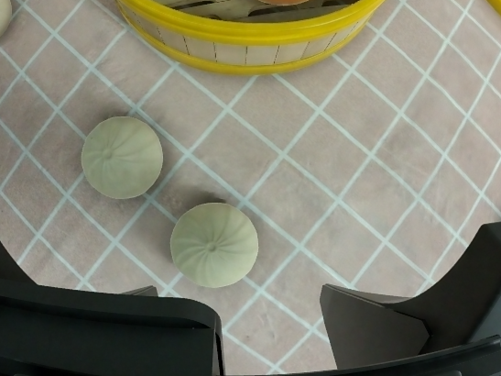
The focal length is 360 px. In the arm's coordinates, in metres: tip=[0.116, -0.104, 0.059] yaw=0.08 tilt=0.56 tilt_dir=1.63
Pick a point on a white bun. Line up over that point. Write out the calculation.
White bun: pixel (225, 243)
Spot straight below the gripper: (238, 271)
Error right in the image: about -0.007 m
Error up in the image: about 0.018 m
Image right, in the arm's axes = (cos(yaw), sin(yaw)) = (cos(0.08), sin(0.08)) = (0.997, 0.080)
Image up, in the arm's axes = (-sin(yaw), cos(yaw)) = (-0.080, 0.997)
Move = error right * image right + error up * image up = -0.007 * (0.997, 0.080) + 0.018 * (-0.080, 0.997) = (-0.008, 0.017) m
Target = tip + move = (0.116, -0.104) + (-0.008, 0.017) = (0.108, -0.087) m
Distance to move = sqrt((-0.008)^2 + 0.017^2) = 0.019 m
Lined up before moving (within 0.02 m)? 0.019 < 0.02, so yes
